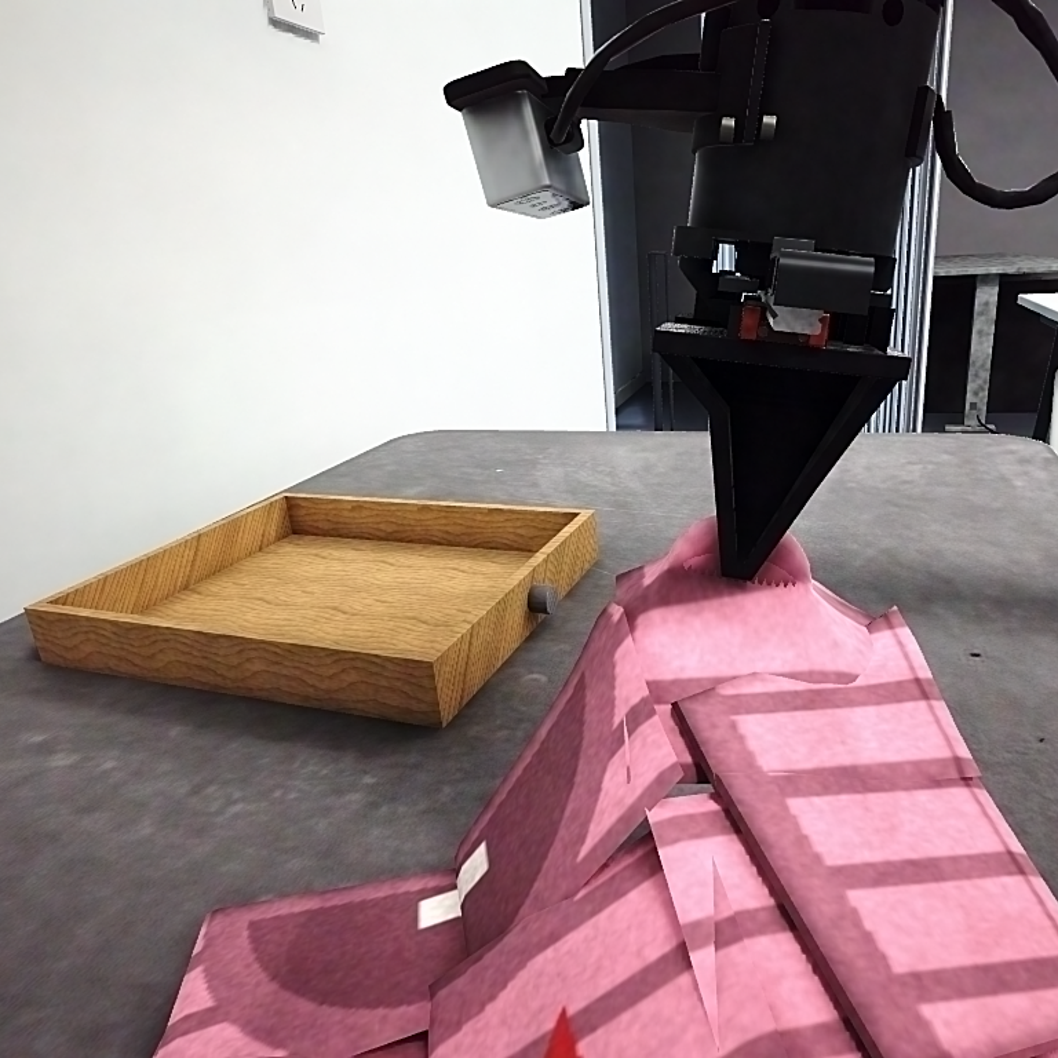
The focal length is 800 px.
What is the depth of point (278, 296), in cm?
83.3
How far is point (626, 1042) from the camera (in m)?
0.175
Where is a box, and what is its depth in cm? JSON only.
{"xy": [263, 591], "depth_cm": 58.0}
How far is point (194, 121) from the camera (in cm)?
71.9
